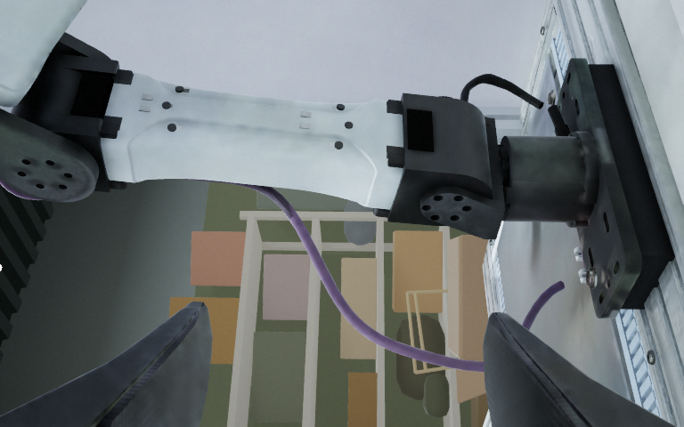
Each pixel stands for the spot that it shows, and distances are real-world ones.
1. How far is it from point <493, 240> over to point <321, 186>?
61.0 cm
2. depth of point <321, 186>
50.5 cm
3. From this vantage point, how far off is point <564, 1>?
69.8 cm
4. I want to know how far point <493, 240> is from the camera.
106.5 cm
